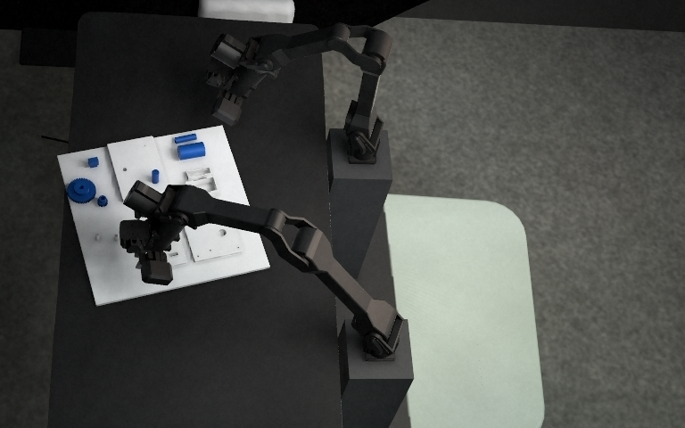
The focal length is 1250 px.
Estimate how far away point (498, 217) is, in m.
3.503
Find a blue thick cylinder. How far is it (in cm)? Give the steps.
Pixel: (184, 151)
Endpoints: (178, 153), (205, 148)
Apparent span = √((205 - 178)² + (153 - 148)²) = 27 px
Physical span ≈ 6.1 cm
Depth = focal length · physical span / apparent span = 1250 · 6.1 / 27 = 282.4 cm
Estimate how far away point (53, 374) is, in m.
2.533
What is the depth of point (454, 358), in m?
3.255
